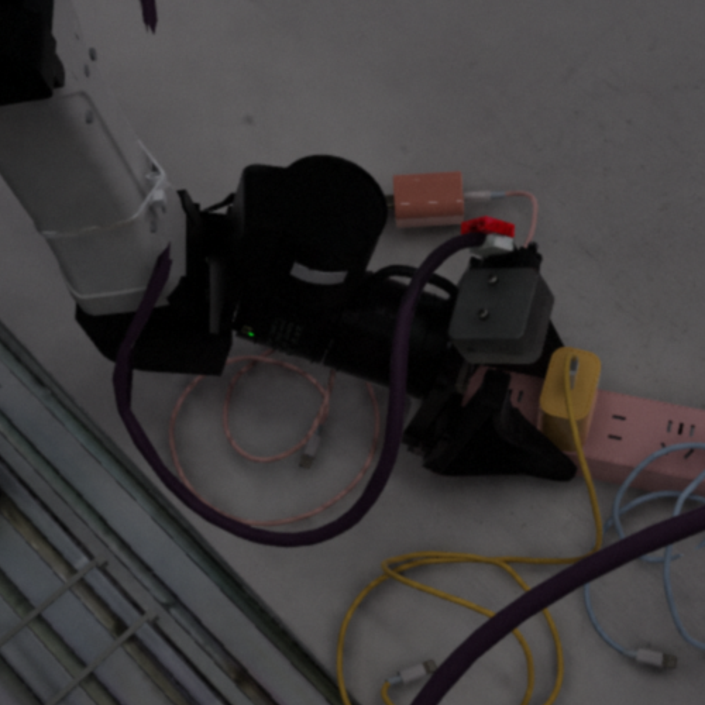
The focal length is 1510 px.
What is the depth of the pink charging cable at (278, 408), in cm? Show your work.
Actual size ≈ 6.2 cm
Edges: (225, 398), (326, 417)
Size in the image = sqrt((326 - 225)^2 + (417 - 398)^2) = 103 px
Depth = focal length * actual size / size in the image = 1510 * 6.2 / 103 = 90.9 cm
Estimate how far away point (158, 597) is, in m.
0.868
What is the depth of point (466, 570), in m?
0.843
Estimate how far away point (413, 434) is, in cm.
83.1
